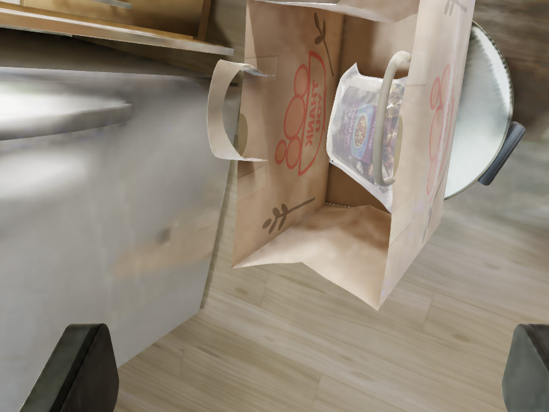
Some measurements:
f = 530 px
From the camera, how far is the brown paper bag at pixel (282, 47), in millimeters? Roughly 540 mm
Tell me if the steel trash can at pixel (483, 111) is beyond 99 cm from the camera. No
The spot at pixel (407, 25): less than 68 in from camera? Yes
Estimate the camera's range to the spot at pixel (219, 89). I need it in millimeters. Roughly 414 mm
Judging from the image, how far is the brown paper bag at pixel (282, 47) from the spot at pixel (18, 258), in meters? Roughly 0.658 m
